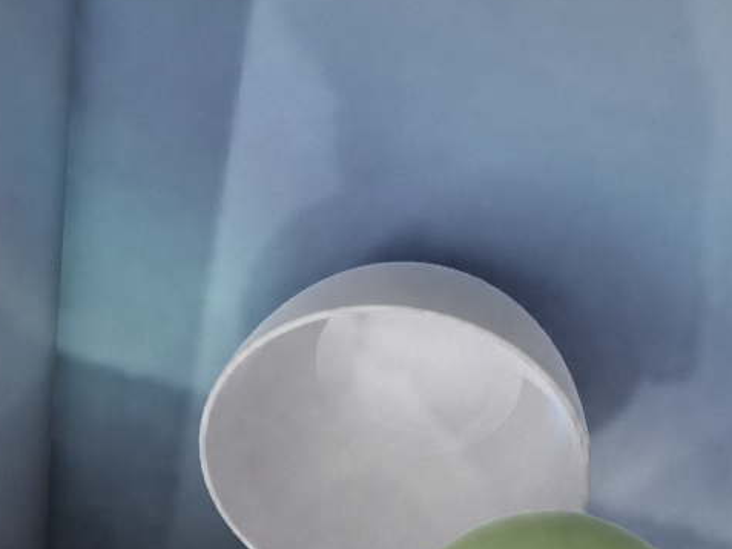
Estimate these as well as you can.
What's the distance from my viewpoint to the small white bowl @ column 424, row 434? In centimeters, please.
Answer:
29.1
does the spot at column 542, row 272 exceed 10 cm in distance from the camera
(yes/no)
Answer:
Yes.
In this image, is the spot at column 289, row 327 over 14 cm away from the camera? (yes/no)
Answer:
Yes.
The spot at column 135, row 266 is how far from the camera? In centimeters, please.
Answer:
28.5
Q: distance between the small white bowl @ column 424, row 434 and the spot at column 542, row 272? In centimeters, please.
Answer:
7.0
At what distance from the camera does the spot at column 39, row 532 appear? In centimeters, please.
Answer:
34.1
